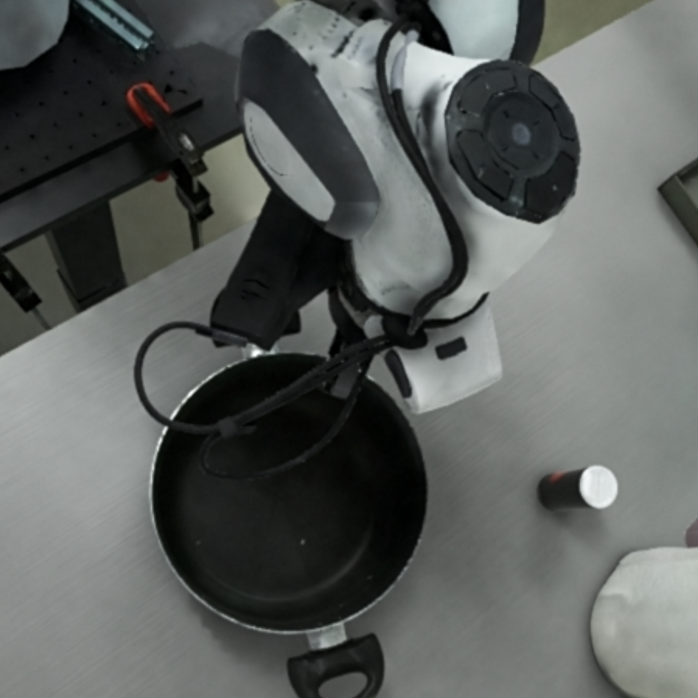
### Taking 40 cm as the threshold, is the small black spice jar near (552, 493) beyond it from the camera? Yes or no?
Yes

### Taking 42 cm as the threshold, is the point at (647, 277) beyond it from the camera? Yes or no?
Yes

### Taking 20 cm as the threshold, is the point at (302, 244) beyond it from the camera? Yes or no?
Yes

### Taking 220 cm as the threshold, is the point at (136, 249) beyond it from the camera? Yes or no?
No

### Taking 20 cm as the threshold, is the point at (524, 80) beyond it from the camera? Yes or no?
Yes

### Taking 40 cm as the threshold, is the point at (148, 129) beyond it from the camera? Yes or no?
Yes

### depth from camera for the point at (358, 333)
Around 48.1 cm

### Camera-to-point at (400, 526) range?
Around 68.5 cm

